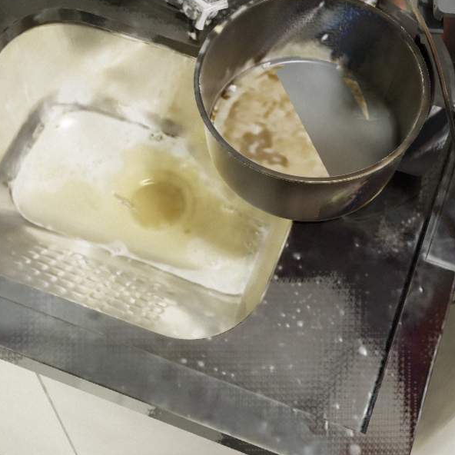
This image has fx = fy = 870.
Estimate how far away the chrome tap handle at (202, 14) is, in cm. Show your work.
Real span ~ 3.2 cm
Edges: (199, 29), (206, 0)
Span in the image = sqrt((206 - 199)**2 + (29 - 0)**2) = 30 px
Depth = focal length * real span / span in the image = 870 * 3.2 / 30 = 92.8 cm
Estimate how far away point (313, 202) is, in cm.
80.9
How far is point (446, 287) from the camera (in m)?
0.81
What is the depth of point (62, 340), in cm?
76.8
